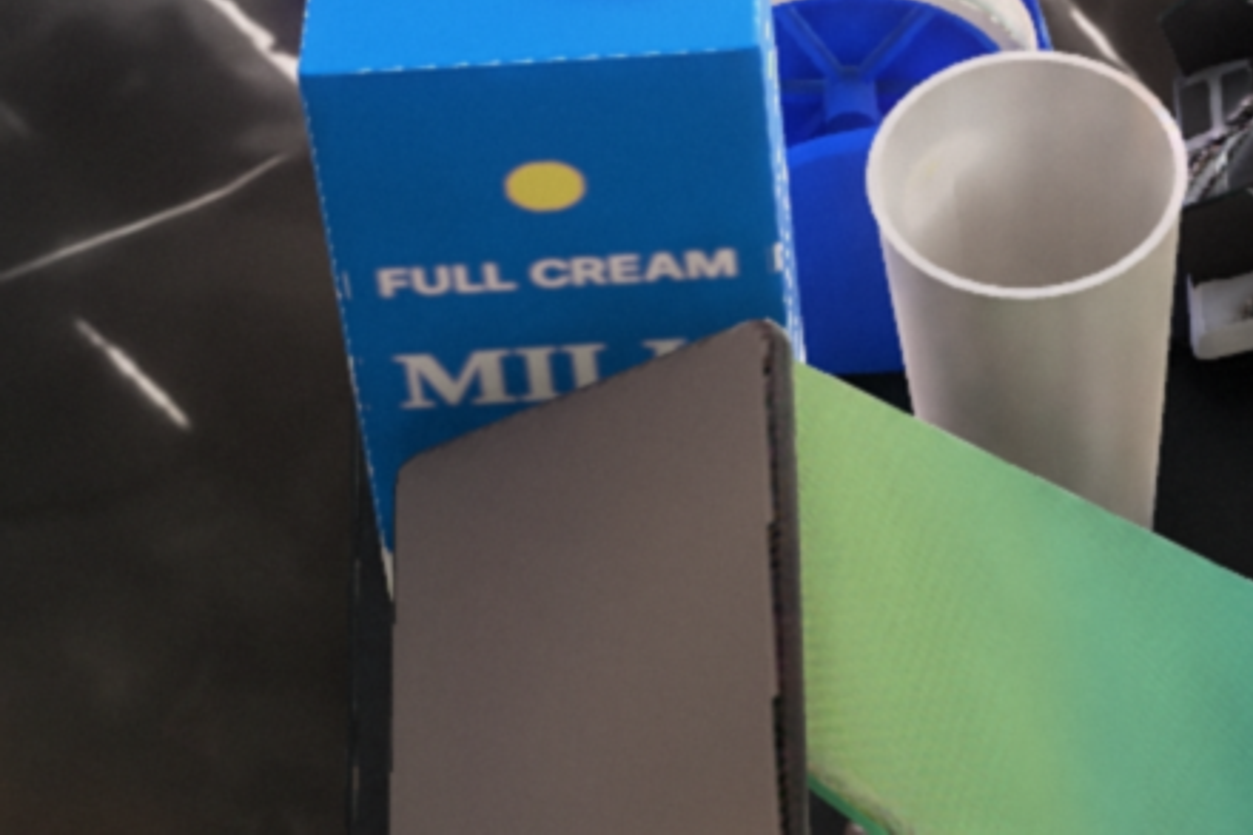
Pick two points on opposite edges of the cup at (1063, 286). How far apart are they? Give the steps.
Physical span ≈ 6.2 cm
Opposite edges: (885, 268), (1172, 297)
Span in the image = √((1172 − 885)² + (297 − 268)²) = 288 px
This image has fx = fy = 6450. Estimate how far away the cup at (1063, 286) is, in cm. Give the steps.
Distance from the camera = focal length × physical span / span in the image = 6450 × 6.2 / 288 = 138.9 cm
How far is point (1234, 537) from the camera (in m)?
1.449
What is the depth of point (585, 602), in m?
1.286
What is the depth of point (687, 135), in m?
1.298
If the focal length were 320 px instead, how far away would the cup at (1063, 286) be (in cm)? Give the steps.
Distance from the camera = focal length × physical span / span in the image = 320 × 6.2 / 288 = 6.9 cm
